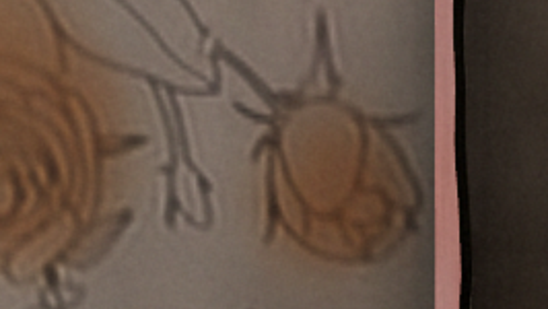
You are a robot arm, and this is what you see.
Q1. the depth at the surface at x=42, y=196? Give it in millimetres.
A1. 128 millimetres.

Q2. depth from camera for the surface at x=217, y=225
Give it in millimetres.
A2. The depth is 126 millimetres.

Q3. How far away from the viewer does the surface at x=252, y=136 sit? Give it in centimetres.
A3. The camera is 12.2 centimetres from the surface at x=252, y=136.

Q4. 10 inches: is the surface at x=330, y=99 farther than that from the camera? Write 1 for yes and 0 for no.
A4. 0

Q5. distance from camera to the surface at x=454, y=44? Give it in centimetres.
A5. The surface at x=454, y=44 sits about 7.7 centimetres away.

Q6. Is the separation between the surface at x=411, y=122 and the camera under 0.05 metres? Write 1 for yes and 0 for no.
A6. 0

